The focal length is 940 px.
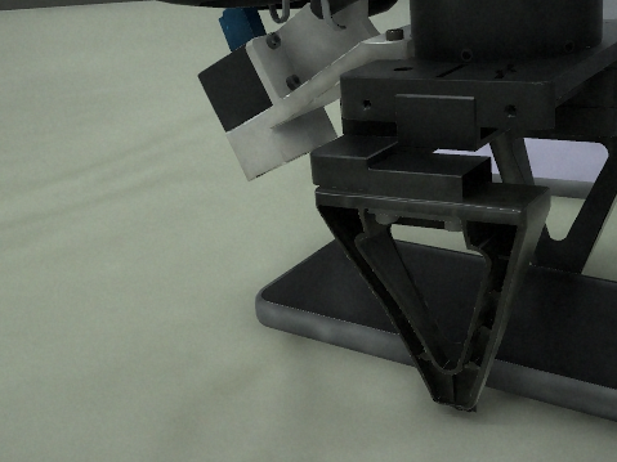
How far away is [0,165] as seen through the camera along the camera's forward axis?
55.5 cm

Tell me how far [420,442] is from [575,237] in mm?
116

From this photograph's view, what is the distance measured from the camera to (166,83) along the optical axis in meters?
0.731

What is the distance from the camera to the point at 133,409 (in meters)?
0.301

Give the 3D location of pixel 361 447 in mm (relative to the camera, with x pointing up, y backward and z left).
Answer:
(-63, -277, -15)

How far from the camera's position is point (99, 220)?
458 millimetres

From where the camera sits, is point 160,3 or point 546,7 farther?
point 160,3

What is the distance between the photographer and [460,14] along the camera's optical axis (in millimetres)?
268

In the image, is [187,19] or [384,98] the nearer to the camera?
[384,98]

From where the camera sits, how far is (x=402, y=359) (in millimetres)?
317

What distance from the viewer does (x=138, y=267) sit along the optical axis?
15.90 inches

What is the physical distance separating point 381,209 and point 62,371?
13.8cm

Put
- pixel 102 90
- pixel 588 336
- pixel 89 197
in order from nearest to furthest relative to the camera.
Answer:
pixel 588 336 → pixel 89 197 → pixel 102 90

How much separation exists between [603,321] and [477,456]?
78 mm

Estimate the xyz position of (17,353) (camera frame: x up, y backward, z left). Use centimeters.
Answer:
(-4.5, -34.0, 10.6)

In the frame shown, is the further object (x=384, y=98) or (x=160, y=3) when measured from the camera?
(x=160, y=3)

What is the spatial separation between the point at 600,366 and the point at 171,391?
5.36 inches

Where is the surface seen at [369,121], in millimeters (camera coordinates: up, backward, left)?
(32, -275, -18)

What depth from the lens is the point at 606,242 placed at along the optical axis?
0.400 meters

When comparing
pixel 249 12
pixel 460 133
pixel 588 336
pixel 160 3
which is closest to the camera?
pixel 460 133

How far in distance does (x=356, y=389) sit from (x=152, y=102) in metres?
0.416

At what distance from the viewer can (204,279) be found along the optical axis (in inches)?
15.26

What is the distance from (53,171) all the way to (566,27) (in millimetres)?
348
